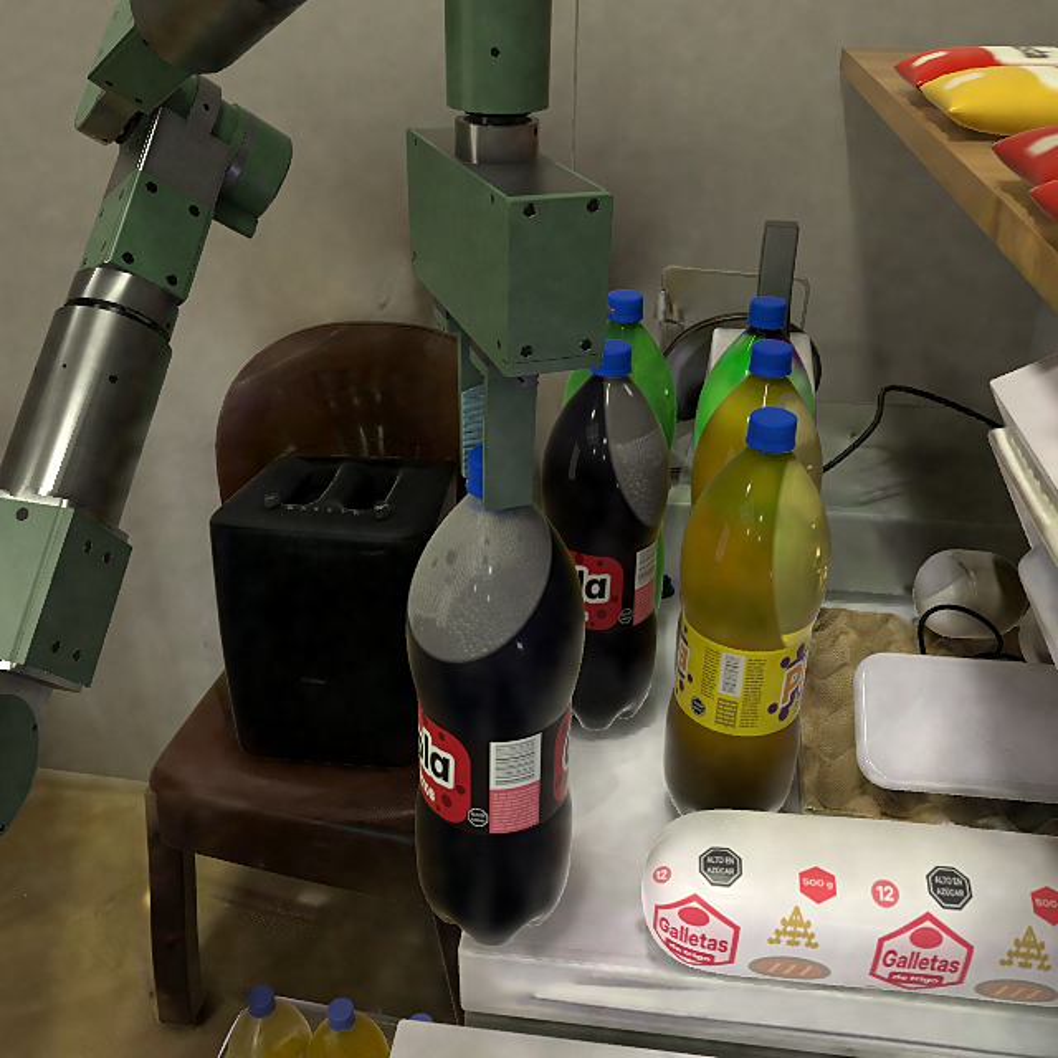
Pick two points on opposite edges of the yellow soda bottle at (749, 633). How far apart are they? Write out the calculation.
True span ≈ 8.6 cm
Edge pixels: (681, 628), (809, 639)
Span in pixels = √((809 - 681)² + (639 - 628)²) = 128 px
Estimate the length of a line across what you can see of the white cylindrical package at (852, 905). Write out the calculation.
True span ≈ 10.4 cm
Edge pixels: (845, 986), (861, 818)
Span in pixels = √((861 - 845)² + (986 - 818)²) = 169 px
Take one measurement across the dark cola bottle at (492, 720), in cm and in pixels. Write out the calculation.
True span ≈ 8.5 cm
Edge pixels: (418, 720), (570, 720)
Span in pixels = 570 - 418 = 152 px
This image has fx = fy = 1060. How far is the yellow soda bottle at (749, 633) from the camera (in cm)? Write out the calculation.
Depth = focal length · true span / span in pixels = 1060 · 8.6 / 128 = 71.2 cm
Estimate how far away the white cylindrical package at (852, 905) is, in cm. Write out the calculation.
Depth = focal length · true span / span in pixels = 1060 · 10.4 / 169 = 65.2 cm
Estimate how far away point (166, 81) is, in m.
0.56
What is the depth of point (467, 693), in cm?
55.1
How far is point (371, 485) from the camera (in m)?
1.34
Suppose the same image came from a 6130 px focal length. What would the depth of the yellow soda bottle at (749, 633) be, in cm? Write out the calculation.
Depth = focal length · true span / span in pixels = 6130 · 8.6 / 128 = 411.9 cm
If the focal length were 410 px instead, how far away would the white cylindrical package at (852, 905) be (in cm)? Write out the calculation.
Depth = focal length · true span / span in pixels = 410 · 10.4 / 169 = 25.2 cm
